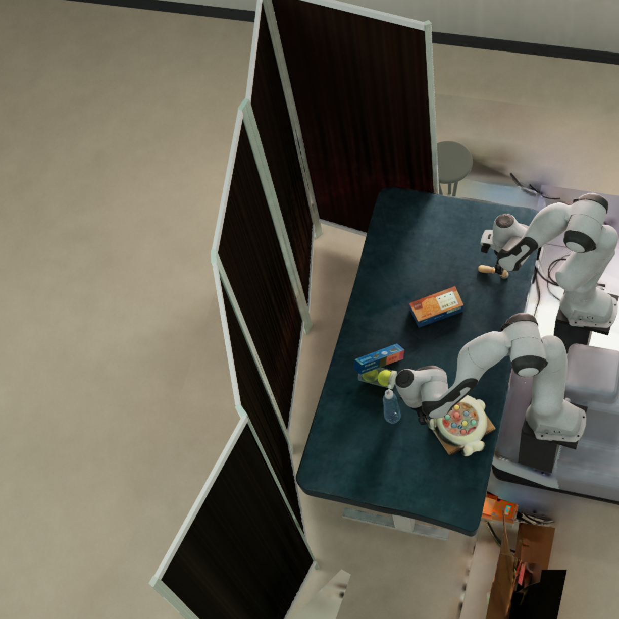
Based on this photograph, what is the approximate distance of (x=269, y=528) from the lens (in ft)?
13.000

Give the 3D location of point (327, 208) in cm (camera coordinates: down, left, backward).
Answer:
(-48.9, -8.7, -538.4)

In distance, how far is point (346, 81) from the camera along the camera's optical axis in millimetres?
4416

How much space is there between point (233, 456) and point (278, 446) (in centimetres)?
111.9

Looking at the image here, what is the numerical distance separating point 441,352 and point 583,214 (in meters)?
0.902

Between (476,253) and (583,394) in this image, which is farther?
(476,253)

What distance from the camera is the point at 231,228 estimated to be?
3.804 meters

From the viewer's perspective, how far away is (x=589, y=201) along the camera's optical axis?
150.46 inches

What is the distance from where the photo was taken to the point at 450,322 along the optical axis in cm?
448.7

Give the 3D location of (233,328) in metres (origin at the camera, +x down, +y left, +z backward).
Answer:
(0.065, 0.255, -3.691)

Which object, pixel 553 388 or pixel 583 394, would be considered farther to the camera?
pixel 583 394

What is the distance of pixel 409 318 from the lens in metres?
4.520

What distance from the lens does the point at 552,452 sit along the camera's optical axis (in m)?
4.326

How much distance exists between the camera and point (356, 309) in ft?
14.997

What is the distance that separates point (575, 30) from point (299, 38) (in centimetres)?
206.7

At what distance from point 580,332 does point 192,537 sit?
1963 millimetres

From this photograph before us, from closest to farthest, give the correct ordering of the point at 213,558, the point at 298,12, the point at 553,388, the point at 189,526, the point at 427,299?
the point at 189,526 < the point at 213,558 < the point at 553,388 < the point at 298,12 < the point at 427,299
